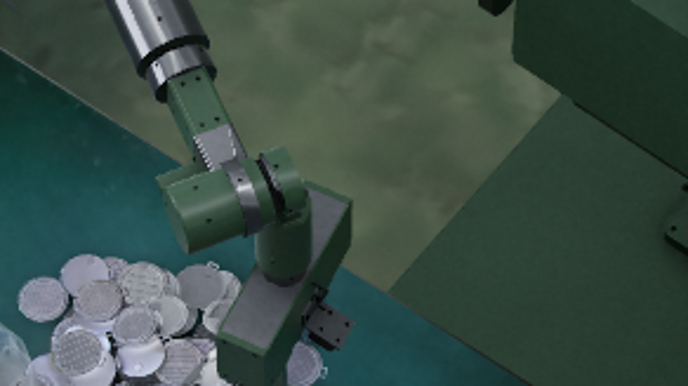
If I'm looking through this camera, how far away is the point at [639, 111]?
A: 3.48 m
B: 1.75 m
A
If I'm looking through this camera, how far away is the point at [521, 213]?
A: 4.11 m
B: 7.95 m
A
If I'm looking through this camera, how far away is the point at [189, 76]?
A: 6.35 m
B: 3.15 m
B
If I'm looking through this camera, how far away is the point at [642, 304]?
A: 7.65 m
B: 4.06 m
B
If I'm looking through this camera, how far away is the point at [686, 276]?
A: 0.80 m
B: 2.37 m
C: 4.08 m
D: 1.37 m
C
